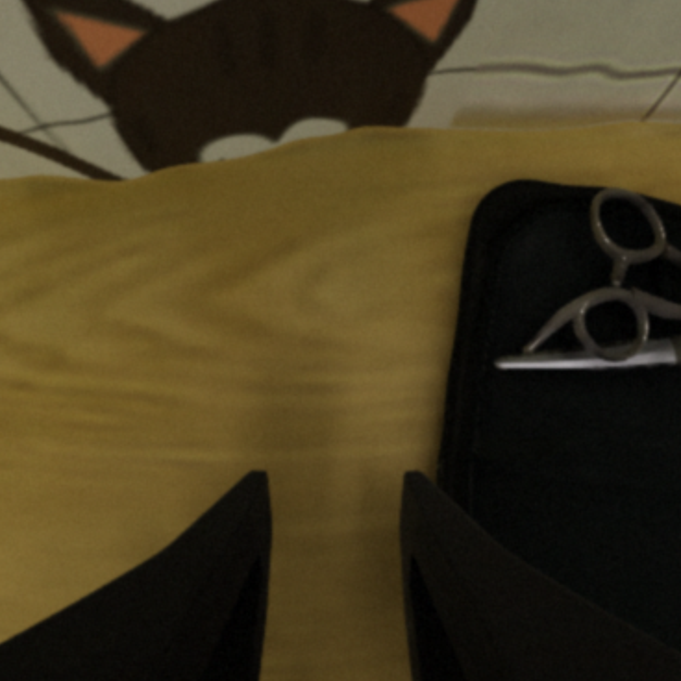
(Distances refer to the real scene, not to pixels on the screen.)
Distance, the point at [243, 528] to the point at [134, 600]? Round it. Estimated: 2 cm.
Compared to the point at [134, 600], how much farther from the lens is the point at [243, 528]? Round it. 2 cm farther.
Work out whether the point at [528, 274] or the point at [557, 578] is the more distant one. I'd go with the point at [528, 274].
